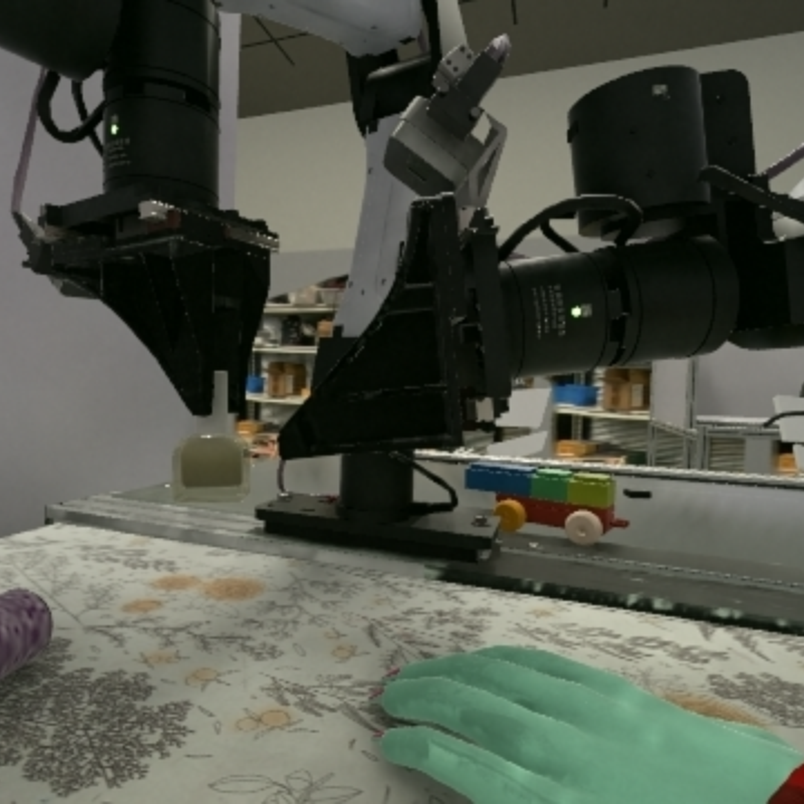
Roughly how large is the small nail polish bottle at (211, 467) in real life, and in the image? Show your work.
Actual size ~ 3.6 cm
Edges: (172, 467), (249, 467)
Size in the image = 249 - 172 = 77 px
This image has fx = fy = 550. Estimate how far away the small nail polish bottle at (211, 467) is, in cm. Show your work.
Depth = focal length * actual size / size in the image = 550 * 3.6 / 77 = 25.7 cm
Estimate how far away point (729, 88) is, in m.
0.244
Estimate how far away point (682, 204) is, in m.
0.241
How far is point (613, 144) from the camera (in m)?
0.244
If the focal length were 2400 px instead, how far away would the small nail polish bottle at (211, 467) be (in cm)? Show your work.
Depth = focal length * actual size / size in the image = 2400 * 3.6 / 77 = 112.2 cm
